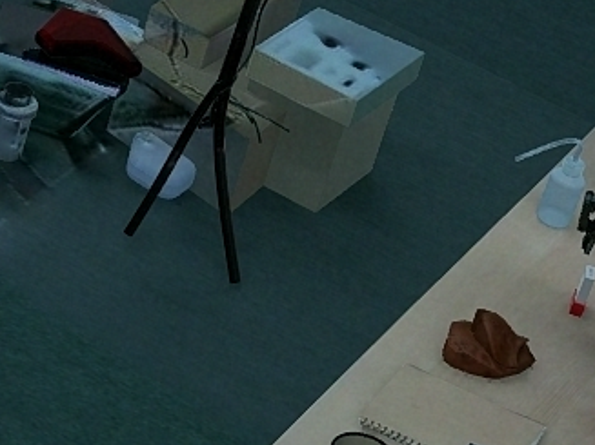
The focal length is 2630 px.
What is the distance between the camera and the brown spiral notebook located at (463, 435)? -> From the lens, the brown spiral notebook located at (463, 435) is about 3.41 m away.
What is the distance between the camera and the white squeeze bottle located at (566, 189)? -> From the lens, the white squeeze bottle located at (566, 189) is about 3.87 m away.
What is the distance between the camera and point (570, 253)? -> From the lens, point (570, 253) is about 3.86 m away.
What is the distance between the camera and point (450, 400)? -> From the lens, point (450, 400) is about 3.45 m away.
What is the distance between the camera and point (519, 416)? -> From the lens, point (519, 416) is about 3.46 m away.
